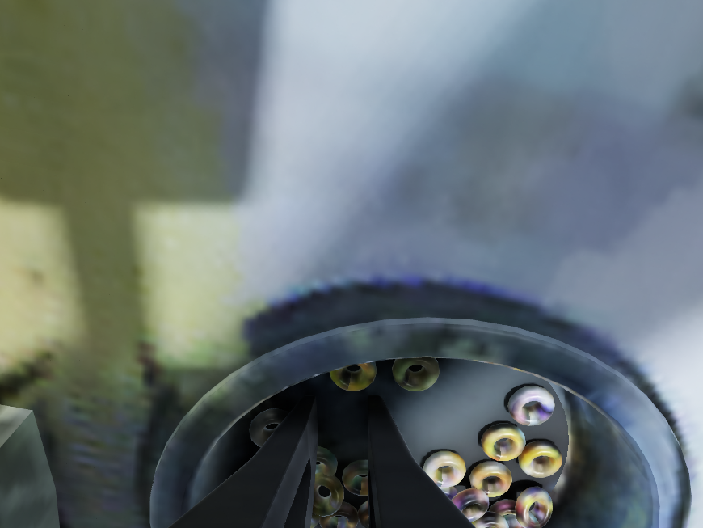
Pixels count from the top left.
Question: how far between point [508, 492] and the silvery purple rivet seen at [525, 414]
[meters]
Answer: approximately 0.031 metres

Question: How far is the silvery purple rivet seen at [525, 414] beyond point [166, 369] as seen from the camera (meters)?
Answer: approximately 0.027 metres

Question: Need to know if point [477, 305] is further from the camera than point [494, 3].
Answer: yep

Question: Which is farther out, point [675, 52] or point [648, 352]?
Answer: point [648, 352]

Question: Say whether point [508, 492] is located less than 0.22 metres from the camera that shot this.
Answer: yep

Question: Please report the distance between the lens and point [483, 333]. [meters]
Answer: approximately 0.085 metres

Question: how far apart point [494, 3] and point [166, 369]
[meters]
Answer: approximately 0.083 metres

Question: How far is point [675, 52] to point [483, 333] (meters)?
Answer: approximately 0.051 metres

